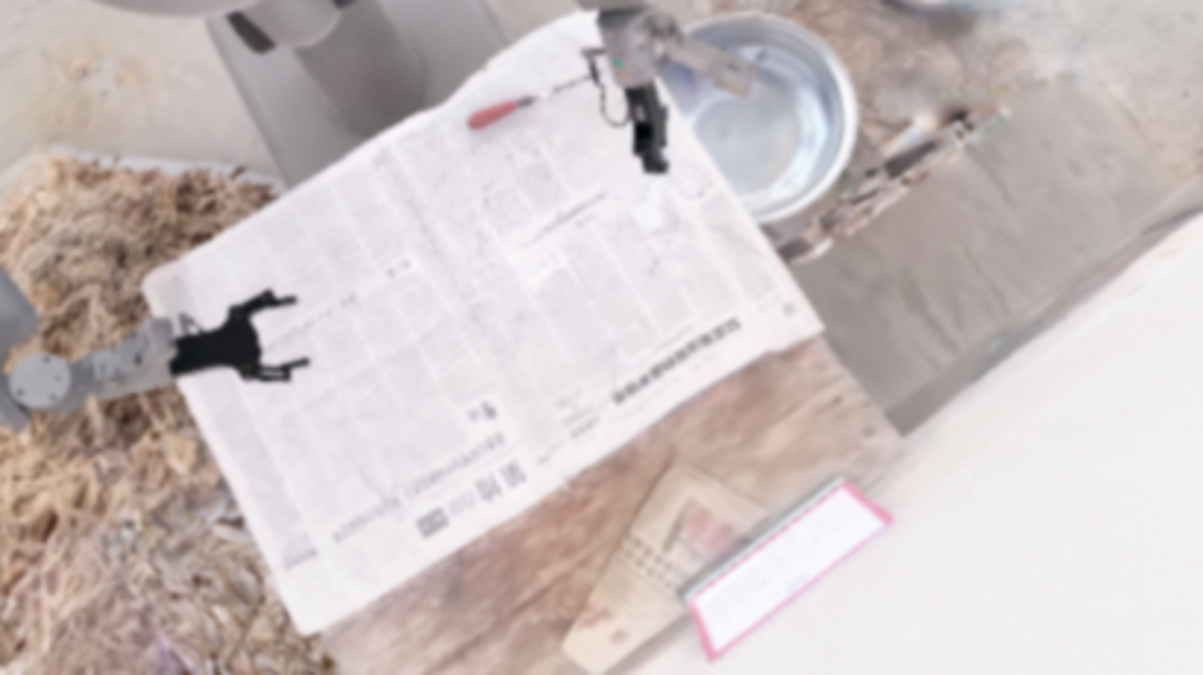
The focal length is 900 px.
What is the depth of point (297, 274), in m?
1.25
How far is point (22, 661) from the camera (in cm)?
149.7
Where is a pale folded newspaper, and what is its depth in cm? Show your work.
Position in the image: (699, 517)
Edges: (601, 674), (721, 485)
Size in the image = √((721 - 601)² + (674 - 485)²) = 224 px
Physical size ≈ 27.9 cm
Depth = focal length · physical size / size in the image = 900 · 27.9 / 224 = 112.1 cm
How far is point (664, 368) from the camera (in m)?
1.19
